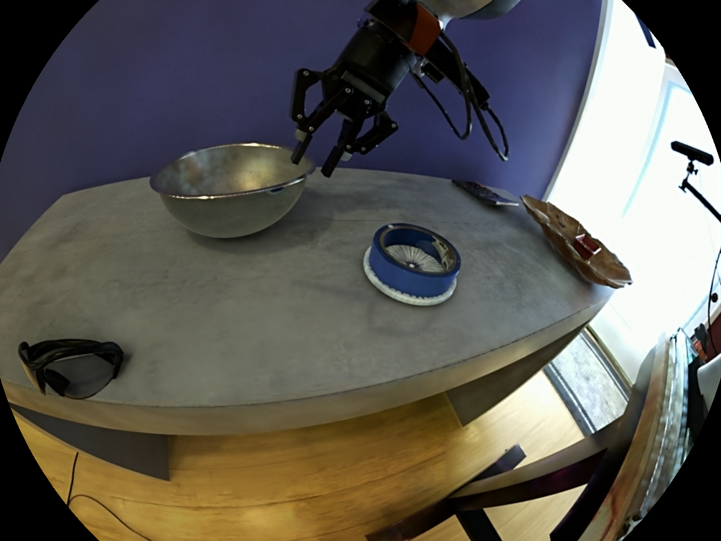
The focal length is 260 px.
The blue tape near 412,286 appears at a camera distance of twenty-three centimetres.
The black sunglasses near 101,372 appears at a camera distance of eleven centimetres.
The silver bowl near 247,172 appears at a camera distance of thirty-four centimetres.
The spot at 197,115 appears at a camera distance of thirty-five centimetres.
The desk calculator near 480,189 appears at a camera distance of fifty-five centimetres.
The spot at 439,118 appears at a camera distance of fifty-two centimetres.
